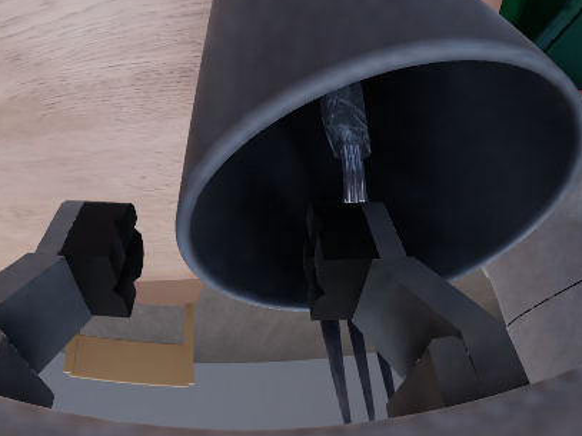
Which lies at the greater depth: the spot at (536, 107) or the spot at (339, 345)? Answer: spot at (339, 345)
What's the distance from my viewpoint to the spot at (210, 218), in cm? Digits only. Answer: 8.8
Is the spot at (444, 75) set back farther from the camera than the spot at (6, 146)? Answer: No.
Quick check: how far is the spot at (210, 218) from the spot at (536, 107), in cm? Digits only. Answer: 7.9
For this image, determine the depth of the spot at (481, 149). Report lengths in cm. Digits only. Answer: 10.2
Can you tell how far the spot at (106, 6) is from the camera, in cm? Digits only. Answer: 16.8
